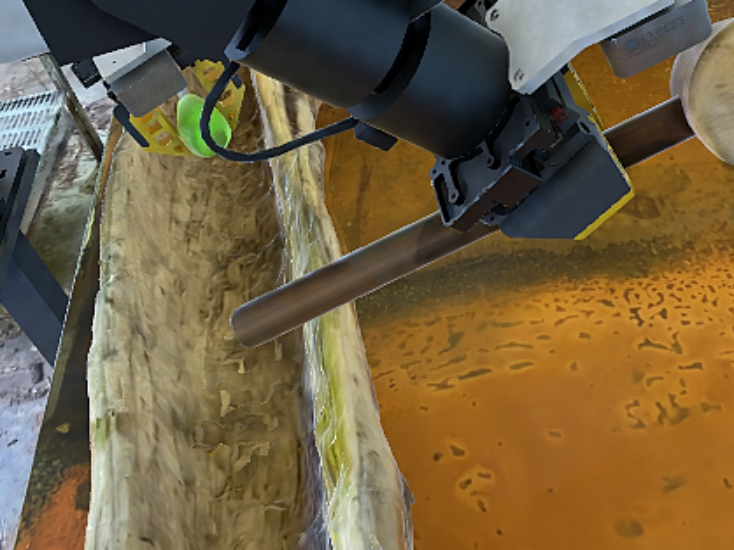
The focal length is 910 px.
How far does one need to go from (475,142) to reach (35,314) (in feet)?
2.41

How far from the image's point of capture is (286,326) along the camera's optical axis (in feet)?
1.57

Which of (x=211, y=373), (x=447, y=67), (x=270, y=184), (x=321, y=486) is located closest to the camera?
(x=447, y=67)

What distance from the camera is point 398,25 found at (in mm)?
329

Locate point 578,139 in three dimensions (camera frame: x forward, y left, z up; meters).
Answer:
(0.364, -0.087, 0.055)

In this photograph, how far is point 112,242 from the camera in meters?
0.70

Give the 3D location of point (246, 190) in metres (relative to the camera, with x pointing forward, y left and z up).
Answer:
(0.818, 0.108, 0.076)

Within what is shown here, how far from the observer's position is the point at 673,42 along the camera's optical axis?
0.34 metres

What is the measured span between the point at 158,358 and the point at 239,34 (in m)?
0.37

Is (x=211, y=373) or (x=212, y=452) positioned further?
(x=211, y=373)

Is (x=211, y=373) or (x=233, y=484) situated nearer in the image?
(x=233, y=484)

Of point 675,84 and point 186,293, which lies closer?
point 675,84

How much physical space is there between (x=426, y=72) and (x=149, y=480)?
13.34 inches

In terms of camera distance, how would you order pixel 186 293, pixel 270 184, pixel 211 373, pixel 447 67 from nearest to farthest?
pixel 447 67
pixel 211 373
pixel 186 293
pixel 270 184

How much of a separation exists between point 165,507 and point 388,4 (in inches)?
14.26

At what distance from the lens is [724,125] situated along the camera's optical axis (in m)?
0.35

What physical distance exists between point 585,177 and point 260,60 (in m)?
0.14

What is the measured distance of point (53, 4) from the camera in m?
0.28

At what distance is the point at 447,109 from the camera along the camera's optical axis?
35.2 centimetres

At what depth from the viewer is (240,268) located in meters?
0.75

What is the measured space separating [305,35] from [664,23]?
13.4 centimetres

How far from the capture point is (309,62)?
324 millimetres

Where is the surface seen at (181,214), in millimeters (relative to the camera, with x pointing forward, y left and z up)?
(793, 160, 53)
